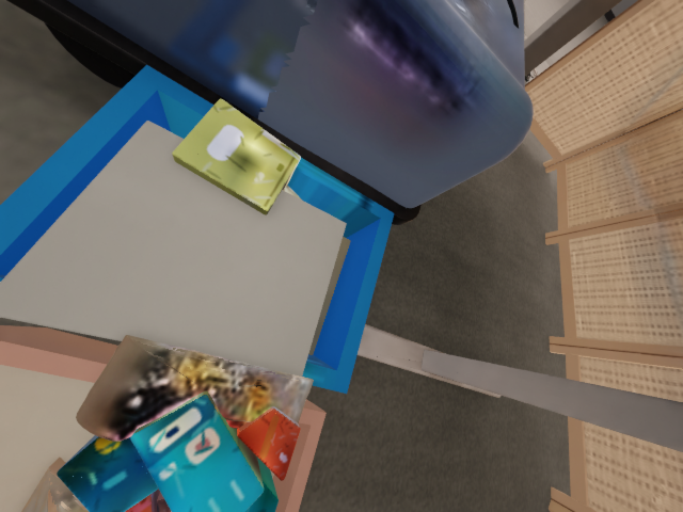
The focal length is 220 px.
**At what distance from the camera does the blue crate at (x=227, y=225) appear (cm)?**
26.9

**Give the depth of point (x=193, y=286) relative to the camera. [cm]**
24.1

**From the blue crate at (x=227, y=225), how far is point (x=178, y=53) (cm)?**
22.1

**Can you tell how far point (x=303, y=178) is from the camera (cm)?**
35.2

